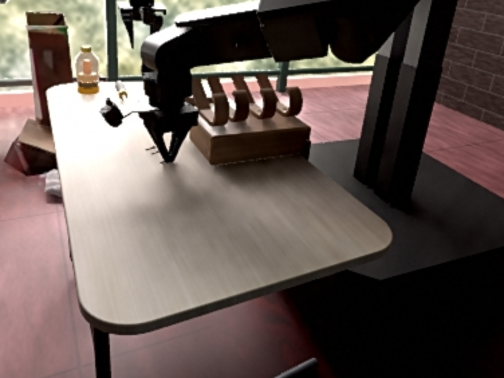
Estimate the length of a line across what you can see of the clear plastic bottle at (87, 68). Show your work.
Real size ≈ 11.2 cm
Edge pixels: (87, 45), (87, 94)
Apparent size = 94 − 45 = 49 px
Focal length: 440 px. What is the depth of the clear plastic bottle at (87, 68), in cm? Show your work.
Distance = focal length × real size ÷ apparent size = 440 × 11.2 ÷ 49 = 100.6 cm
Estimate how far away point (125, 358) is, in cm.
92.5
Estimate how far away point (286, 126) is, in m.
0.80
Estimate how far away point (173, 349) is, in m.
0.96
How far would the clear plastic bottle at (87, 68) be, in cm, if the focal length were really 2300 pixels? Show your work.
Distance = focal length × real size ÷ apparent size = 2300 × 11.2 ÷ 49 = 525.7 cm
